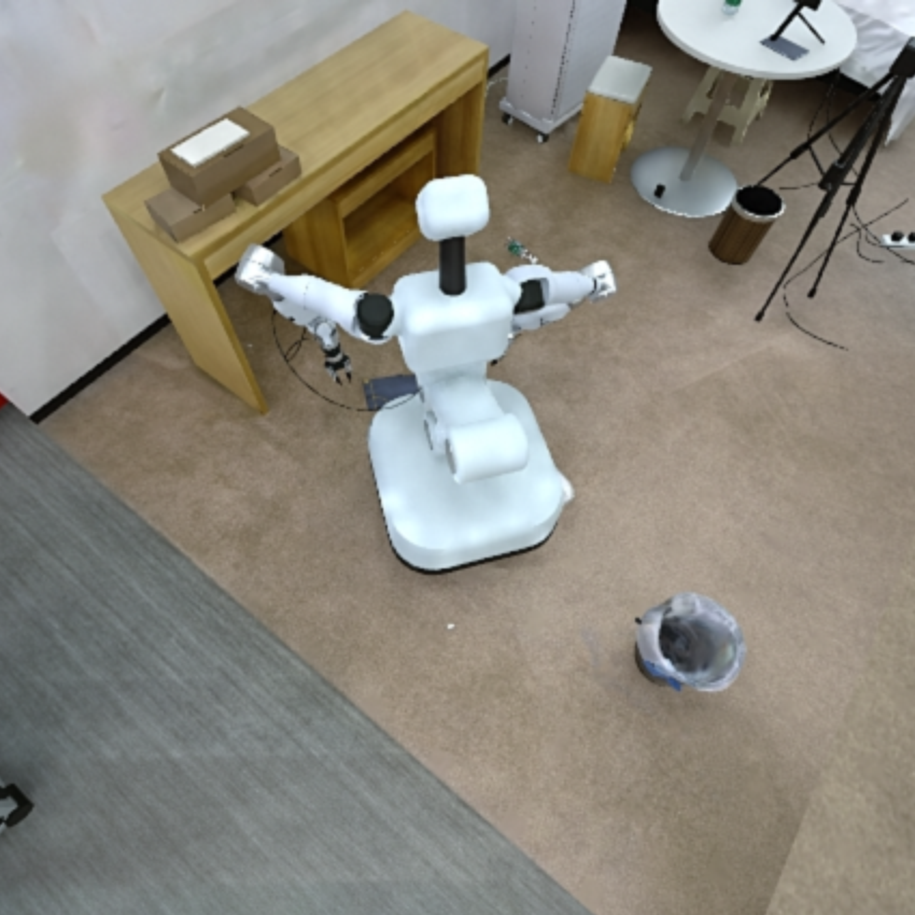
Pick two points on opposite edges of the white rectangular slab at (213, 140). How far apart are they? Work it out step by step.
True size: about 18.4 cm
Opposite edges: (181, 159), (238, 126)
Size in the image = sqrt((238 - 181)^2 + (159 - 126)^2) = 66 px
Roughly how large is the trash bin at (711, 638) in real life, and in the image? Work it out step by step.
True size: about 25.9 cm
Opposite edges: (691, 592), (691, 686)
Size in the image = 686 - 592 = 94 px
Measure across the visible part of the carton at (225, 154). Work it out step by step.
True size: about 32.2 cm
Opposite edges: (170, 186), (273, 128)
Size in the image = sqrt((273 - 170)^2 + (186 - 128)^2) = 118 px
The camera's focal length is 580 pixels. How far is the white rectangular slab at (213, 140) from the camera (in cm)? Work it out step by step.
Depth = focal length * true size / size in the image = 580 * 18.4 / 66 = 161.7 cm
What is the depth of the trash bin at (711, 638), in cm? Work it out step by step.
Depth = focal length * true size / size in the image = 580 * 25.9 / 94 = 159.8 cm
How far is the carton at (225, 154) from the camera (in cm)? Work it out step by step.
Depth = focal length * true size / size in the image = 580 * 32.2 / 118 = 158.3 cm
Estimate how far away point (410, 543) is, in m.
1.739
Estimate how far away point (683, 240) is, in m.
2.757
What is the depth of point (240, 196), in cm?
166.1
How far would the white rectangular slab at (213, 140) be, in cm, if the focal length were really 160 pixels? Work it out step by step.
Depth = focal length * true size / size in the image = 160 * 18.4 / 66 = 44.6 cm
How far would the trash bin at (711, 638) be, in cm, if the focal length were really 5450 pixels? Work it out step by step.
Depth = focal length * true size / size in the image = 5450 * 25.9 / 94 = 1501.6 cm
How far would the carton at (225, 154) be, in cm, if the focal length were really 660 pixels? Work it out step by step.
Depth = focal length * true size / size in the image = 660 * 32.2 / 118 = 180.1 cm
